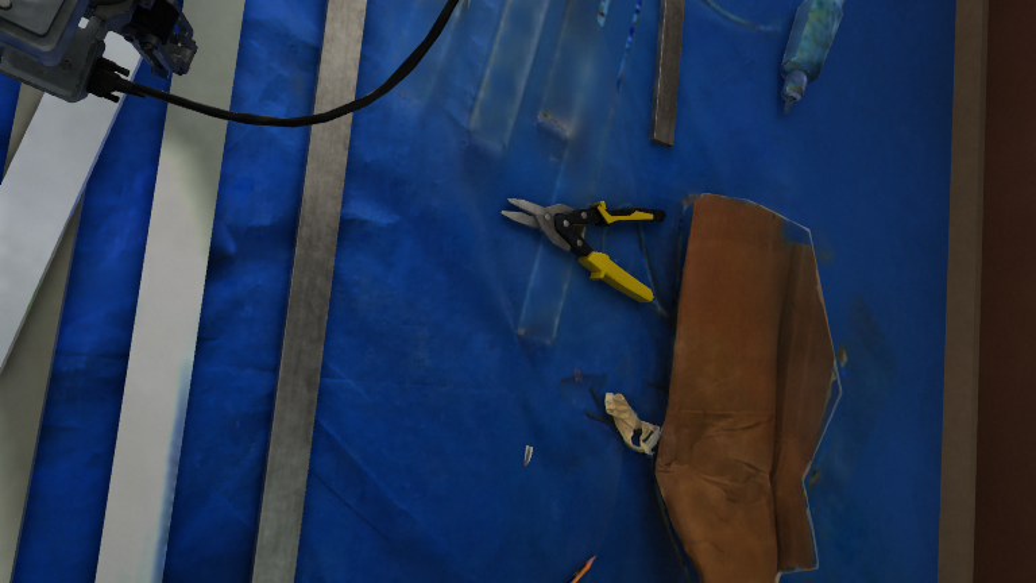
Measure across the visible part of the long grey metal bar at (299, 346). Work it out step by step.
True size ≈ 3.9 cm
Edge pixels: (280, 344), (323, 350)
Size in the image = √((323 - 280)² + (350 - 344)²) = 43 px
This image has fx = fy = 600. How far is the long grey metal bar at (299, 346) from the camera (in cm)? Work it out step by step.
Distance from the camera = focal length · true size / size in the image = 600 · 3.9 / 43 = 54.4 cm
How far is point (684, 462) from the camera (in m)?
0.800
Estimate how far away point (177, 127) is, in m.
0.523
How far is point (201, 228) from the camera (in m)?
0.531
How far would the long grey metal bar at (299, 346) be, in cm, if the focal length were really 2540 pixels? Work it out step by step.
Distance from the camera = focal length · true size / size in the image = 2540 · 3.9 / 43 = 230.4 cm
